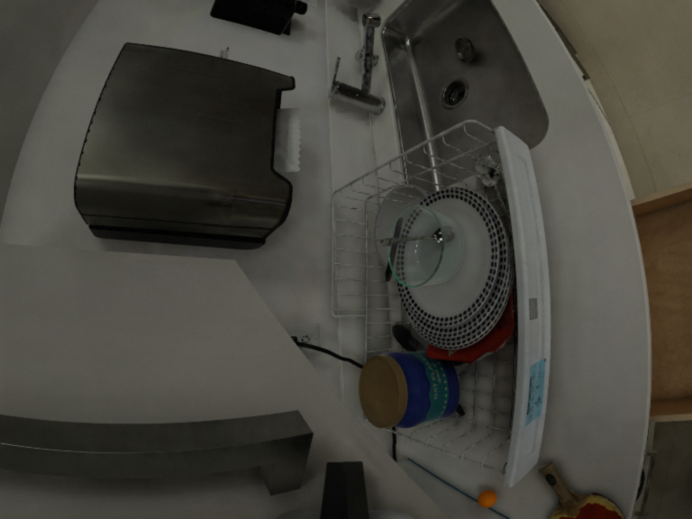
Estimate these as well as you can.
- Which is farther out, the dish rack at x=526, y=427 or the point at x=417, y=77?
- The point at x=417, y=77
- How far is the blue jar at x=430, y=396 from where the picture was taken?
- 567 mm
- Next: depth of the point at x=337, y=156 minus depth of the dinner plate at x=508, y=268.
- 401 mm
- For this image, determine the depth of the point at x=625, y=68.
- 842 mm
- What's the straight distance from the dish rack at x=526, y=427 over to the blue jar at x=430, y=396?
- 216 mm
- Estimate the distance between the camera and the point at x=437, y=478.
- 618 mm
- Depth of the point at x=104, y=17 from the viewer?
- 541 mm
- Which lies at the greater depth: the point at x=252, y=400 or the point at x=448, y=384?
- The point at x=448, y=384
